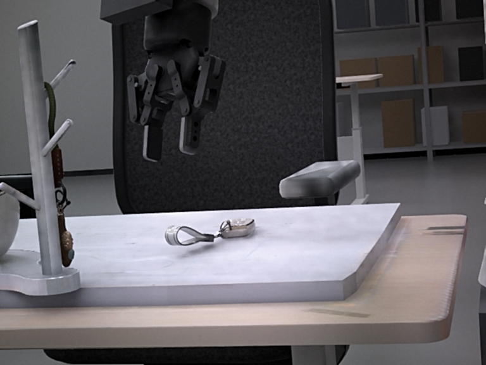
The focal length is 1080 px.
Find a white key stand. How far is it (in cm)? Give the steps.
Position in the image: (44, 265)
Endpoints: (40, 45), (40, 295)
Apparent size = 295 - 45 = 250 px
Physical size: about 24.2 cm
Distance from the camera = focal length * physical size / apparent size = 1080 * 24.2 / 250 = 104.5 cm
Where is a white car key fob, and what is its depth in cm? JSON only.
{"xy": [235, 231], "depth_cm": 129.5}
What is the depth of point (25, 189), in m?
1.898
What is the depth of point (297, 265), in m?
1.103
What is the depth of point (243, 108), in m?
2.191
